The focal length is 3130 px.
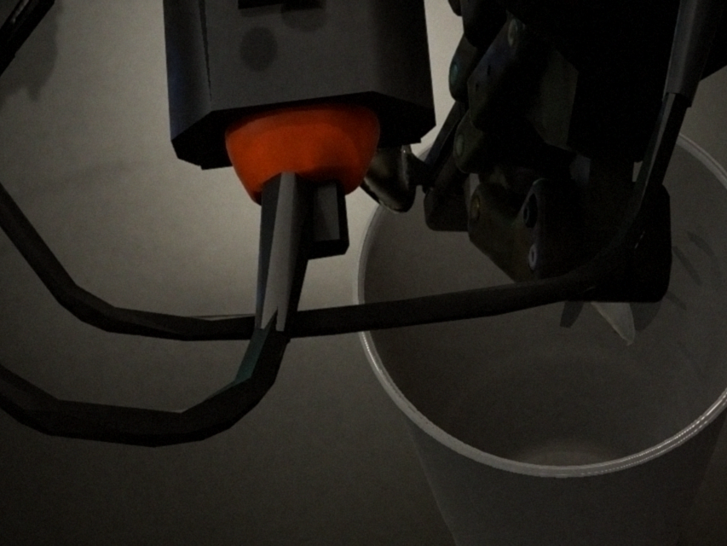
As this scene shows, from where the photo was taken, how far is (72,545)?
2.949 feet

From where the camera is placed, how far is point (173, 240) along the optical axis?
940mm

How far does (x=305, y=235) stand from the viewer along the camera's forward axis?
0.510 metres

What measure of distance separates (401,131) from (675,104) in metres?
0.051

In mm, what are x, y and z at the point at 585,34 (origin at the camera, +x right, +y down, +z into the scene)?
(41, -44, 585)

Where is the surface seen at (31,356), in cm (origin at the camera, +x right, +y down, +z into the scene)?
(-9.8, 2.5, 92.6)

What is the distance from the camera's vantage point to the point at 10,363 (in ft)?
3.036

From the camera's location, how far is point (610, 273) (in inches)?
20.90

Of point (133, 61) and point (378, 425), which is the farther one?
point (133, 61)

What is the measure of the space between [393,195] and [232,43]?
0.181 meters

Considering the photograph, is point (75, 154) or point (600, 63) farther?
point (75, 154)

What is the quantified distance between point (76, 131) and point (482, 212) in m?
0.320

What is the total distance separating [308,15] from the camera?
52.0 centimetres

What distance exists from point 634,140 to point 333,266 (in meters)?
0.327

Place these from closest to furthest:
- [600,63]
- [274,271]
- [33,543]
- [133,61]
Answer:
1. [274,271]
2. [600,63]
3. [33,543]
4. [133,61]

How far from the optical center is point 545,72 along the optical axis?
0.625m

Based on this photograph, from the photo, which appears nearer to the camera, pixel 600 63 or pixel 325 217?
pixel 325 217

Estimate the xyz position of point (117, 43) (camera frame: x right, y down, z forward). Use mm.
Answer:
(-76, -71, 971)

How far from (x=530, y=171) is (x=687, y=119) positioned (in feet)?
0.942

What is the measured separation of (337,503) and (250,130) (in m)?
0.393

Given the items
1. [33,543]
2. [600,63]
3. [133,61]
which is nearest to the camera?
[600,63]

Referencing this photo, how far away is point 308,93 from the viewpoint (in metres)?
0.514

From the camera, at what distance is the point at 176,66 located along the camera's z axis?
527mm
